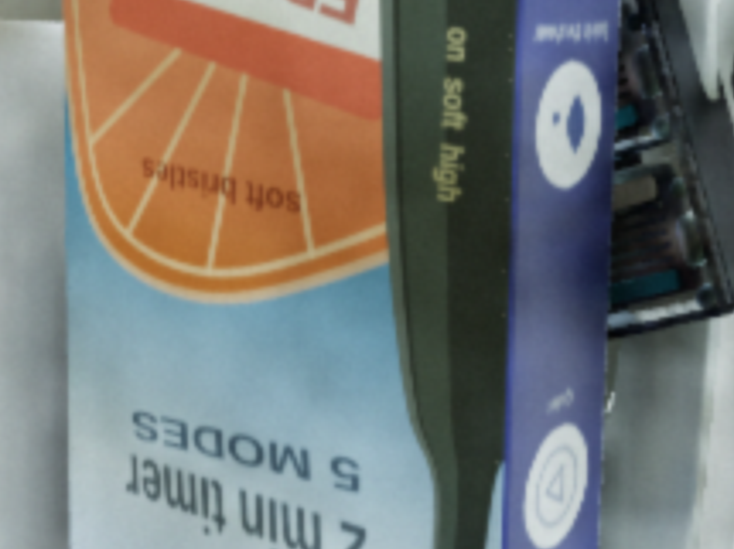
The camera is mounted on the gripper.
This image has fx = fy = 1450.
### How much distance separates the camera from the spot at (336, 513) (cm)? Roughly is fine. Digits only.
18

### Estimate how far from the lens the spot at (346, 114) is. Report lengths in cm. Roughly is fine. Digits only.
17

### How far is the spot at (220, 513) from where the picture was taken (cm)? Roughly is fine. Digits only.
20

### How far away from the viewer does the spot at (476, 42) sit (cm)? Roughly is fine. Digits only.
15

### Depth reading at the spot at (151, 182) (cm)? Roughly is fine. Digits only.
20

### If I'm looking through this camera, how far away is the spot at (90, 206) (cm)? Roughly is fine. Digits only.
21

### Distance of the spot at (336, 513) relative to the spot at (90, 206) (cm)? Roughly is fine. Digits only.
6

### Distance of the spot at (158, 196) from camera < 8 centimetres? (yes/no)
no

